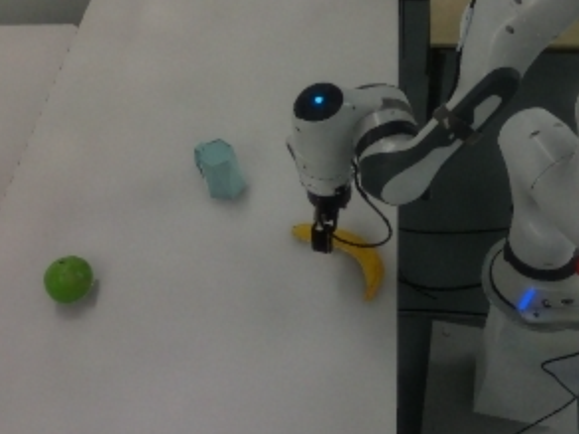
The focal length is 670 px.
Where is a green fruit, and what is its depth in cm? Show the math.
Pixel: (72, 278)
Edge pixels: (44, 279), (92, 279)
Size in the image = 92 - 44 = 48 px
Actual size ≈ 8.1 cm
Depth = focal length * actual size / size in the image = 670 * 8.1 / 48 = 113.1 cm
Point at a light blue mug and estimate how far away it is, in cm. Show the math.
Pixel: (227, 171)
Edge pixels: (208, 143), (233, 197)
Size in the image = sqrt((233 - 208)^2 + (197 - 143)^2) = 60 px
Actual size ≈ 12.1 cm
Depth = focal length * actual size / size in the image = 670 * 12.1 / 60 = 135.1 cm
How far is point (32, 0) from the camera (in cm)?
221.7
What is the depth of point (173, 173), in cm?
137.5
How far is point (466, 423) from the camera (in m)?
1.710
